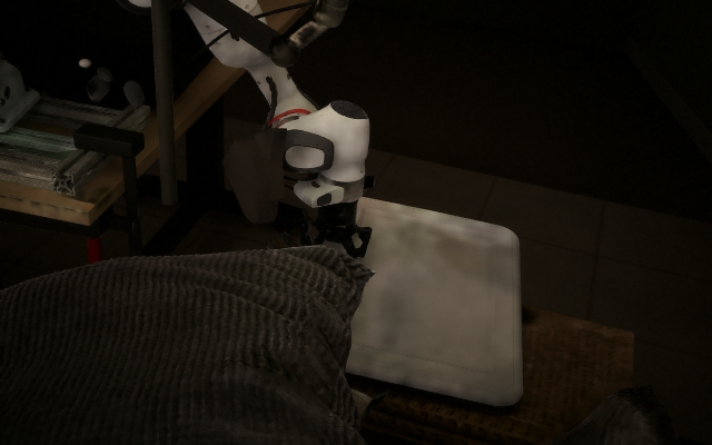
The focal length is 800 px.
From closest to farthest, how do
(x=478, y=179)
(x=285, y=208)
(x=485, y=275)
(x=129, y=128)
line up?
(x=129, y=128) → (x=485, y=275) → (x=285, y=208) → (x=478, y=179)

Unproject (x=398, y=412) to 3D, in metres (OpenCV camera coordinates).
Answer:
(0.074, 0.327, 1.381)

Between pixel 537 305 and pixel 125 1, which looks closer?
pixel 125 1

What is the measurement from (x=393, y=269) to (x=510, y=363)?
1.101 ft

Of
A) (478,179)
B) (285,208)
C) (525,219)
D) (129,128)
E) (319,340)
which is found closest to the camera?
(319,340)

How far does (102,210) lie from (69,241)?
126.7 cm

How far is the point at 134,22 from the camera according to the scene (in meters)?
1.462

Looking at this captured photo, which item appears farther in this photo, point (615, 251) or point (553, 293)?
point (615, 251)

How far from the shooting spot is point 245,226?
8.484ft

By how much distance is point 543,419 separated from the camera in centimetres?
136.7

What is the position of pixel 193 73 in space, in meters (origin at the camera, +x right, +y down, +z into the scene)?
(-0.336, -0.306, 1.650)

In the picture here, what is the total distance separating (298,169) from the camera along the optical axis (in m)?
1.432

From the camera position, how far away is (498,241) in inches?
69.35

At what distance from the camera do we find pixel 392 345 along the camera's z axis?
1432mm

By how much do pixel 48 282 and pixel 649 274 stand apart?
2016 millimetres

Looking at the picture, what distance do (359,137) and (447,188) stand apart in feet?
4.990

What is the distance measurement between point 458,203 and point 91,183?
1.733 m

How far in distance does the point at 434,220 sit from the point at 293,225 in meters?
0.782

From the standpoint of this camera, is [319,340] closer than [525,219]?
Yes

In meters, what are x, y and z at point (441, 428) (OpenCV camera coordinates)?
(0.146, 0.354, 1.376)

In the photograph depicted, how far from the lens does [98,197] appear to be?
1250mm

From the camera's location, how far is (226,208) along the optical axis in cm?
251.9

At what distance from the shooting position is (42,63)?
146.6cm
